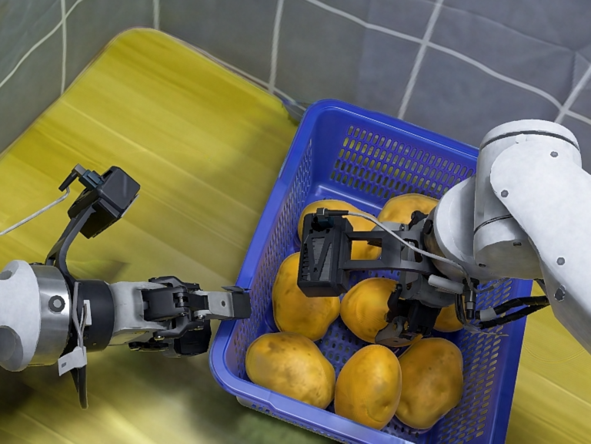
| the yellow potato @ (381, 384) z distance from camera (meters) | 0.787 |
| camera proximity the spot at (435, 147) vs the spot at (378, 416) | spot at (378, 416) |
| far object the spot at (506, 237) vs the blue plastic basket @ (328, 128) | blue plastic basket @ (328, 128) |
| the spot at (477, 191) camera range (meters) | 0.656 |
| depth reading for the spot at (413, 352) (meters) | 0.871 |
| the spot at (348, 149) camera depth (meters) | 0.964 |
